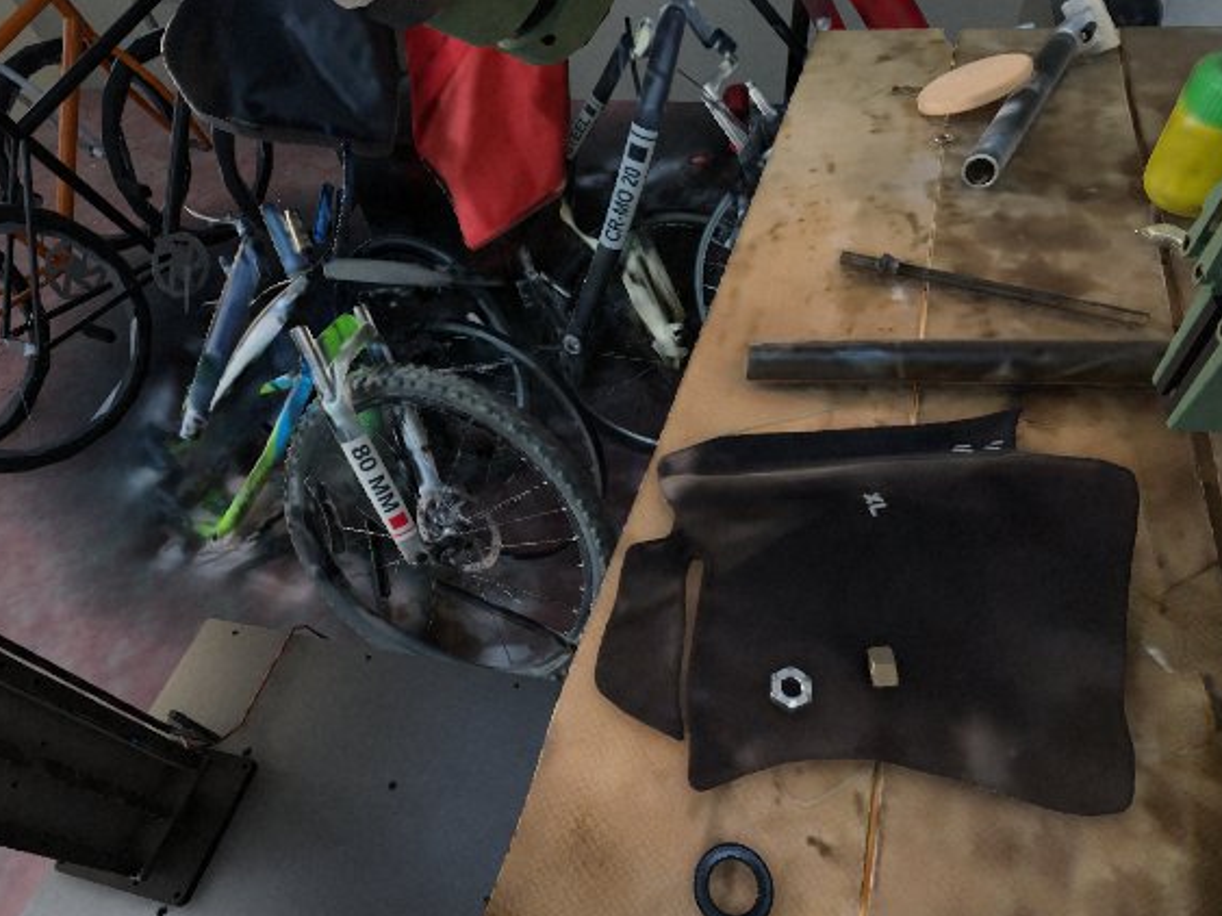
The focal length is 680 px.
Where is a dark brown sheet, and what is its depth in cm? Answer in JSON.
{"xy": [934, 506], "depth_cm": 34.8}
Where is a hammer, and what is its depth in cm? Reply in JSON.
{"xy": [1036, 357], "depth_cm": 38.5}
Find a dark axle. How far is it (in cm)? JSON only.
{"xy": [893, 265], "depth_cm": 46.7}
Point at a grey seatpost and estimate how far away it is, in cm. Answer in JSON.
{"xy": [1090, 27], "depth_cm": 60.9}
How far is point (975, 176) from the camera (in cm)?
53.9
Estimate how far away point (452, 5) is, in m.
0.201
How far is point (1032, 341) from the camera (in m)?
0.389
